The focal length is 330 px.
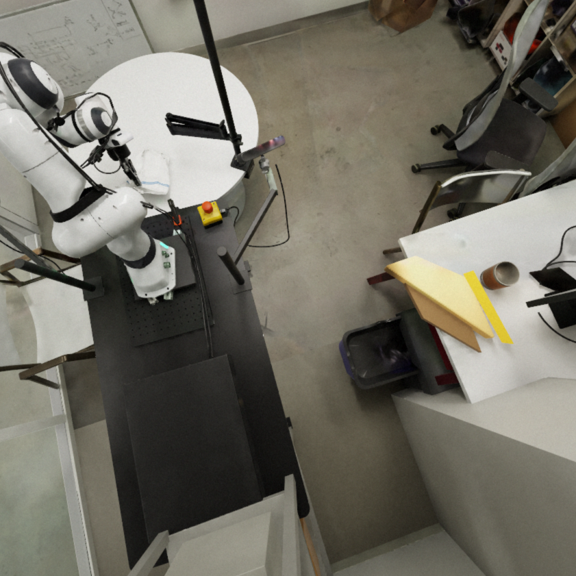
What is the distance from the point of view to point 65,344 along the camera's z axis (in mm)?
1668

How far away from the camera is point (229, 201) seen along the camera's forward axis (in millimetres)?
2246

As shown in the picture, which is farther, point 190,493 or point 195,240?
point 195,240

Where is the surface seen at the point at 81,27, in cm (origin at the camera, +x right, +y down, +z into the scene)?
(-129.5, -164.6, 206.2)

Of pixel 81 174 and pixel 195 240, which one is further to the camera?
pixel 195 240

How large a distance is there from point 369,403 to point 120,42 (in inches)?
112.59

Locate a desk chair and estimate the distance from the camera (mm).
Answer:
(496, 128), 1890 mm

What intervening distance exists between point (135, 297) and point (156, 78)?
1.157m

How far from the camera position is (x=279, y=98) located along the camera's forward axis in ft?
7.913

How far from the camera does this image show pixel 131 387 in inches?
43.85

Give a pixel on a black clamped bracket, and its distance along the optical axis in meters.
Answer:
[193,129], 1.324 meters

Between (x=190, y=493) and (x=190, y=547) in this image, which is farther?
(x=190, y=493)

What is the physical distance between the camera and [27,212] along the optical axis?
2.169 metres

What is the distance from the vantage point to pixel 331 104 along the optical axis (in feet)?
7.861

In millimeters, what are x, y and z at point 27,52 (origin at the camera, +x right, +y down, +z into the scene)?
(-1656, -1501, 2093)

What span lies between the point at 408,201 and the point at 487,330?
1.211 m

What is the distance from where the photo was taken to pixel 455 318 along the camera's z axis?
1.329 meters

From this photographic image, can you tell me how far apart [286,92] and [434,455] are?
8.183ft

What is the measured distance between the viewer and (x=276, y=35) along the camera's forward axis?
252.4cm
